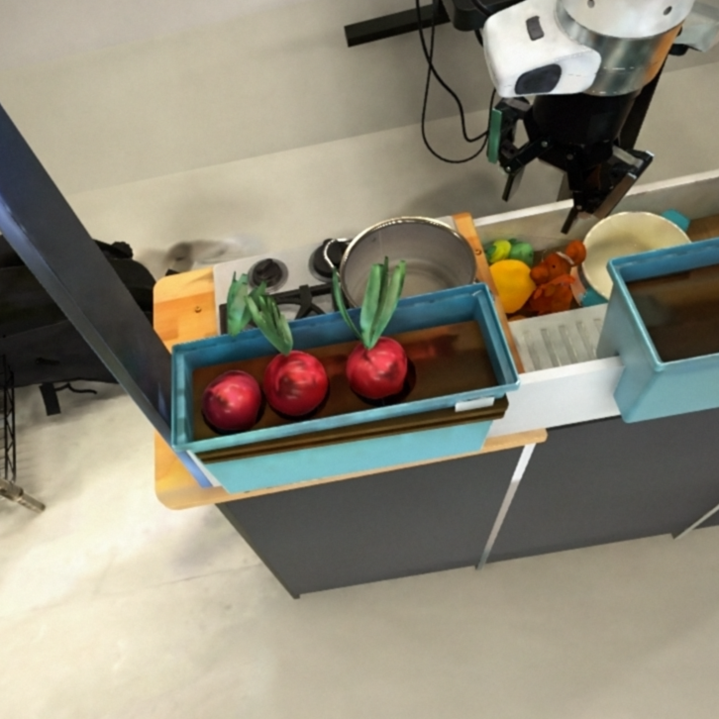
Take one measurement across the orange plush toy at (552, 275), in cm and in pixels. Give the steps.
Actual span: about 4.7 cm
Edge pixels: (531, 268), (573, 282)
Apparent span = sqrt((573 - 531)^2 + (282 - 268)^2) = 44 px
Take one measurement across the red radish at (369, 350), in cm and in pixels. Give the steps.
Actual span: about 9.6 cm
Edge pixels: (369, 274), (370, 398)
Apparent span = sqrt((370 - 369)^2 + (398 - 274)^2) = 124 px
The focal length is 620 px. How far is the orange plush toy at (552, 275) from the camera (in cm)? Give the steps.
Depth = focal length * actual span / apparent span = 620 * 4.7 / 44 = 66.2 cm
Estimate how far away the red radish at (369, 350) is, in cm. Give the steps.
Depth = focal length * actual span / apparent span = 620 * 9.6 / 124 = 48.0 cm
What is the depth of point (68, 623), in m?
1.190
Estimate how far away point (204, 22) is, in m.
2.003
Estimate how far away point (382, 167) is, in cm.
158.6
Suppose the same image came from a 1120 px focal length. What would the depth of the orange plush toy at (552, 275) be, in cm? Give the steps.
Depth = focal length * actual span / apparent span = 1120 * 4.7 / 44 = 119.6 cm
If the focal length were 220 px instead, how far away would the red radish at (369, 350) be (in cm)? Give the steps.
Depth = focal length * actual span / apparent span = 220 * 9.6 / 124 = 17.0 cm
